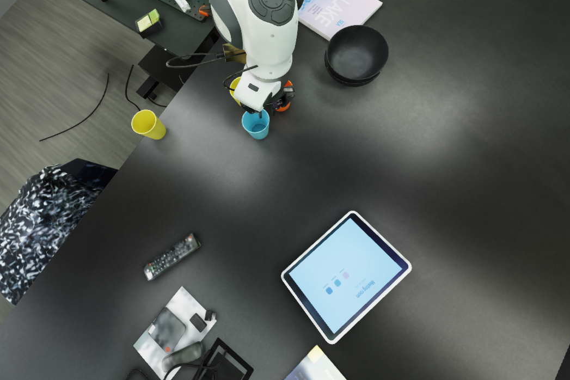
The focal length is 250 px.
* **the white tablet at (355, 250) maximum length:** 10 in
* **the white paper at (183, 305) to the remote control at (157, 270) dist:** 5 in
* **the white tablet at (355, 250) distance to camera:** 25 in
